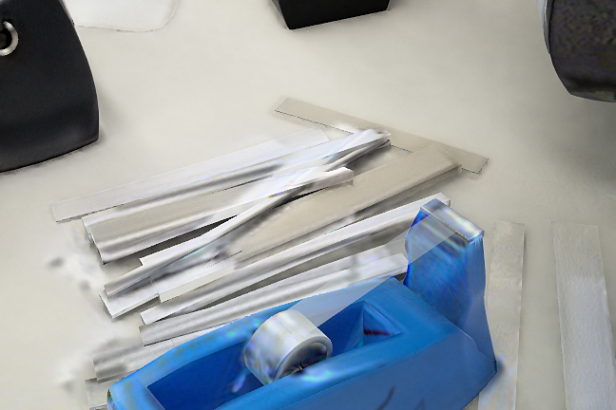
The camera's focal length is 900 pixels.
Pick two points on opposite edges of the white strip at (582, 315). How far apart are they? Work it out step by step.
True span ≈ 3.1 cm
Edges: (559, 317), (609, 313)
Span in pixels = √((609 - 559)² + (317 - 313)²) = 50 px
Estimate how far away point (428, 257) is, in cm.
47.9
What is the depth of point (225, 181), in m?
0.643
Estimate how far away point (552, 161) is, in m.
0.651
